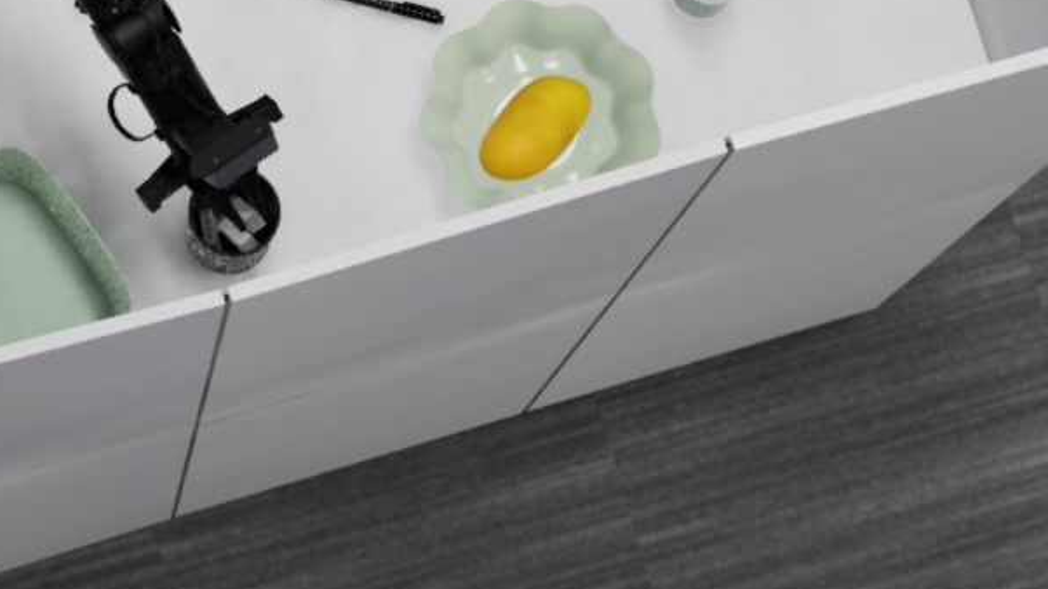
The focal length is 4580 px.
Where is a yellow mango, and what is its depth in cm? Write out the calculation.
Pixel: (528, 152)
Endpoints: (493, 177), (574, 80)
Span in the image = sqrt((574 - 493)**2 + (177 - 80)**2) = 126 px
Physical span ~ 11.9 cm
Depth = focal length * physical span / span in the image = 4580 * 11.9 / 126 = 432.6 cm
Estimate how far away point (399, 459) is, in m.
4.947
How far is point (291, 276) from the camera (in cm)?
350.3
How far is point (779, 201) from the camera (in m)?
3.886
